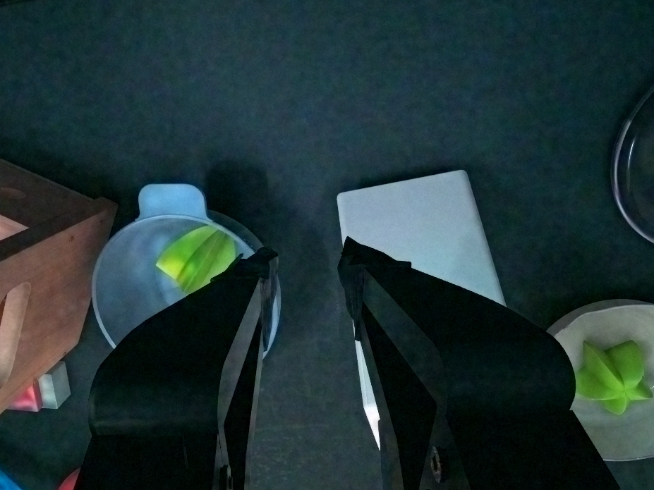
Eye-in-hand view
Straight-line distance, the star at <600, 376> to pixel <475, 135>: 18 centimetres.
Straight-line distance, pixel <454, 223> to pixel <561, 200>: 9 centimetres.
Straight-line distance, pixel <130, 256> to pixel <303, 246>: 12 centimetres.
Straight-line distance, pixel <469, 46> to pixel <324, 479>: 34 centimetres.
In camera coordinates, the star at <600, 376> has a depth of 33 centimetres.
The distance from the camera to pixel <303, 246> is 34 centimetres.
